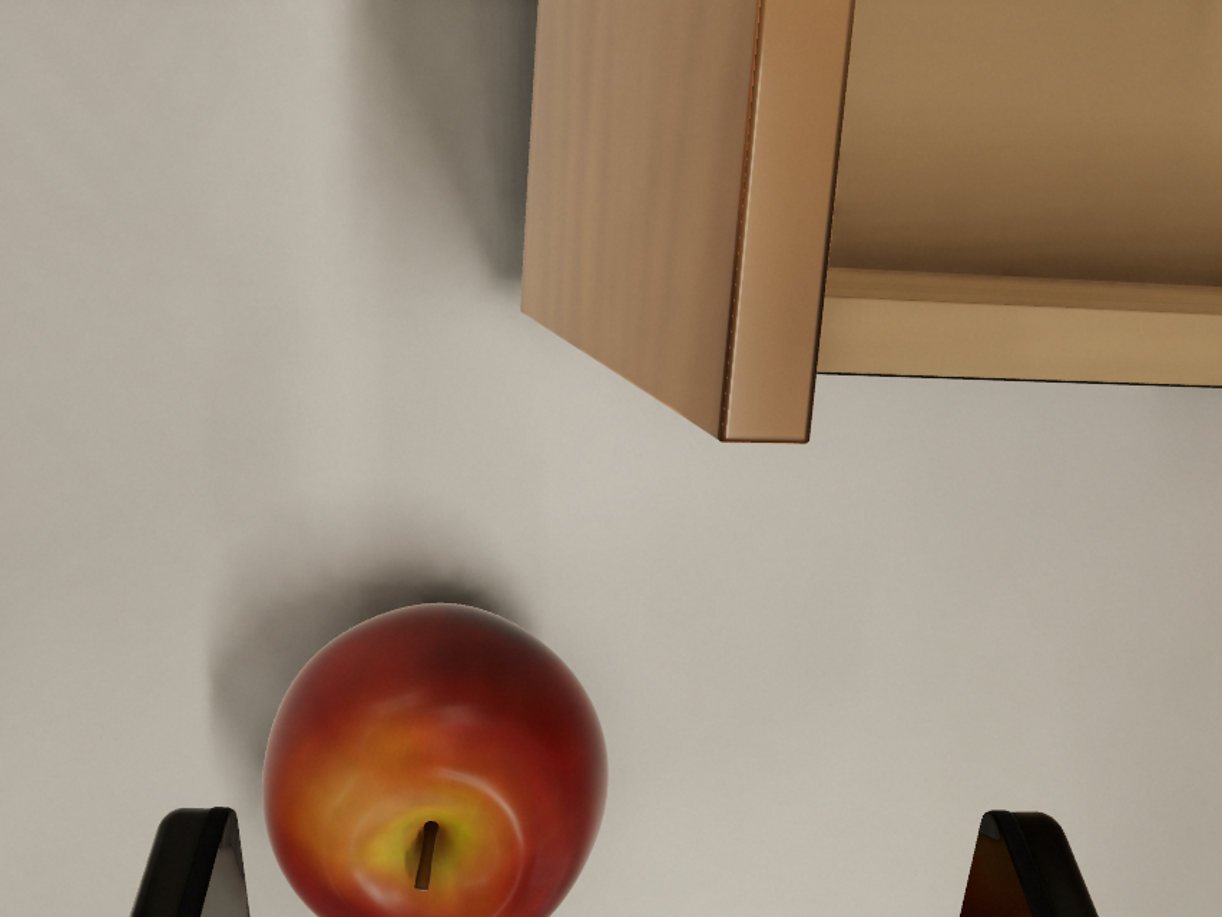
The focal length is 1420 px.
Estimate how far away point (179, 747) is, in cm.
37.3
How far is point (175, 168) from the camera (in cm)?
34.0
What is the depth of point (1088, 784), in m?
0.427
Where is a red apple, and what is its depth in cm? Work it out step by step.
Pixel: (441, 820)
Edge pixels: (263, 760), (607, 760)
Size in pixels = 607 - 263 = 344 px
Real size ≈ 7.9 cm
Depth = focal length * real size / size in pixels = 1420 * 7.9 / 344 = 32.6 cm
